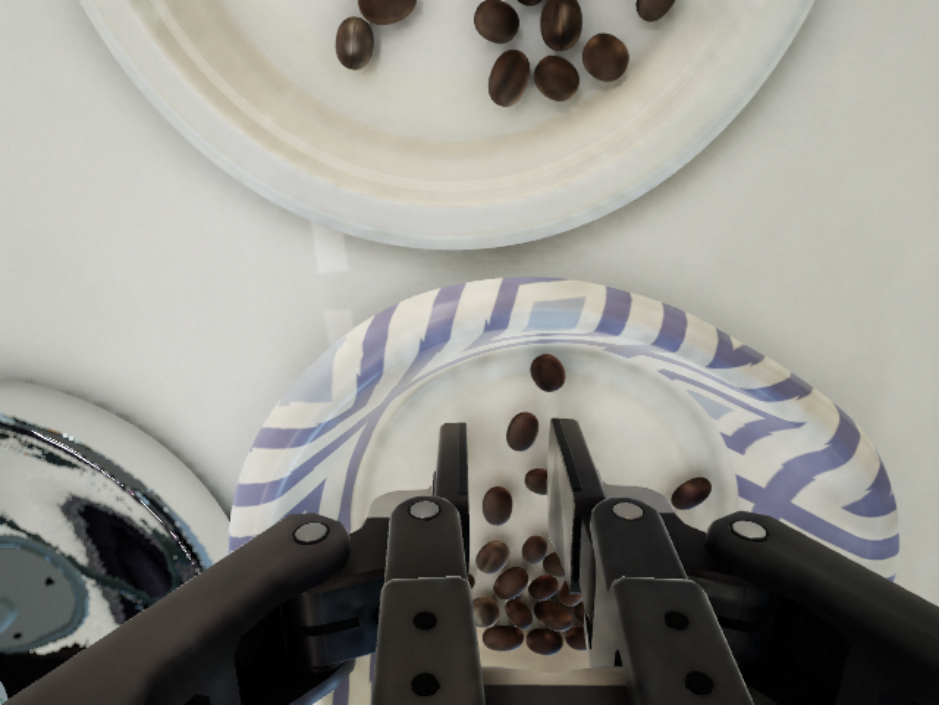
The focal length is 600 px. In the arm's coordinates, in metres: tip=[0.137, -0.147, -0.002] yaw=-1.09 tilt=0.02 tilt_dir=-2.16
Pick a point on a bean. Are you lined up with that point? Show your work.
Bean: at (523, 434)
Spot straight below the gripper: (504, 430)
Gap right in the image ~ 0.004 m
Gap up in the image ~ 0.001 m
Image right, in the arm's axes = (cos(yaw), sin(yaw)) = (cos(-1.09), sin(-1.09)) = (0.462, -0.887)
Image up, in the arm's axes = (-sin(yaw), cos(yaw)) = (0.887, 0.462)
Move = gap right * image right + gap up * image up = 0.004 * (0.462, -0.887) + 0.001 * (0.887, 0.462) = (0.003, -0.003) m
New position = tip + move = (0.137, -0.147) + (0.003, -0.003) = (0.140, -0.150) m
Length of the move = sqrt(0.003**2 + (-0.003)**2) = 0.004 m
Lined up (within 0.02 m)? 0.004 < 0.02, so yes
